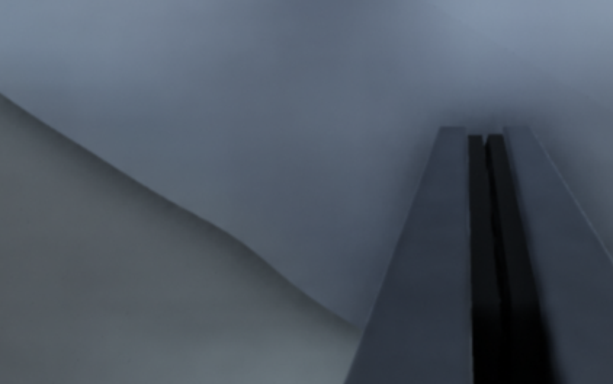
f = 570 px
From the camera's viewpoint, is point (571, 89) closer in than point (54, 192)? Yes
Estimate the distance between the camera and point (161, 229). [m] A rough figure will do. Number only. 0.10
Estimate the camera's range to point (180, 53). [m] A rough figure will do. Number only. 0.11
What depth does the camera see point (26, 332) at, in m? A rough figure will do. Number only. 0.10
